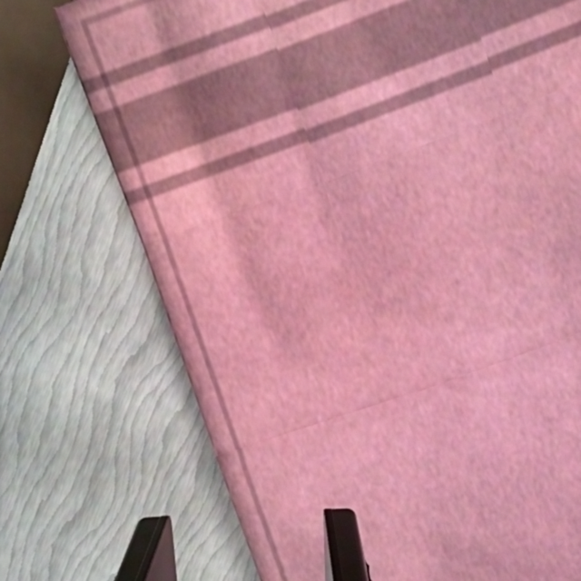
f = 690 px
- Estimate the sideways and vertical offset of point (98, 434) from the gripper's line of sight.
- left: 2 inches / up: 0 inches
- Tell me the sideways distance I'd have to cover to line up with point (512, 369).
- right: 3 inches
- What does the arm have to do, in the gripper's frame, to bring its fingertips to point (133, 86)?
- left: 2 inches / up: 5 inches / forward: 3 inches
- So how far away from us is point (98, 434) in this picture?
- 9 inches
